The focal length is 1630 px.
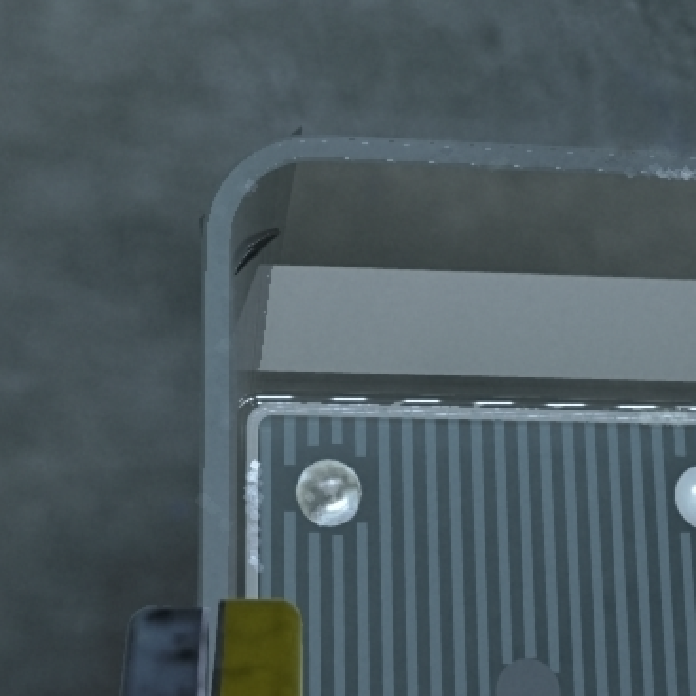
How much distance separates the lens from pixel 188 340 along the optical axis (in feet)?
0.766

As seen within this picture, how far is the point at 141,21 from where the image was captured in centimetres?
24.1

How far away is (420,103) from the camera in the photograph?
248 millimetres

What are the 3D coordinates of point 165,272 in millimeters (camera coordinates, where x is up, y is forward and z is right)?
(11, 235, -26)

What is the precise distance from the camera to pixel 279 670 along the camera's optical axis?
13.0cm

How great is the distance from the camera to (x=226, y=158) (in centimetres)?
24.0

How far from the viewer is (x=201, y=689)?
12.9 centimetres

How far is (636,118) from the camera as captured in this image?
254 mm

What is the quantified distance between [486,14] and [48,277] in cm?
7.9

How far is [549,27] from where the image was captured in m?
0.252

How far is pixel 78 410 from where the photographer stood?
228 millimetres

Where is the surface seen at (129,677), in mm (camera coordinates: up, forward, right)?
(-26, 130, -17)

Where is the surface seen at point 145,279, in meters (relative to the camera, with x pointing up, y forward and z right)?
(0.010, 0.234, -0.029)
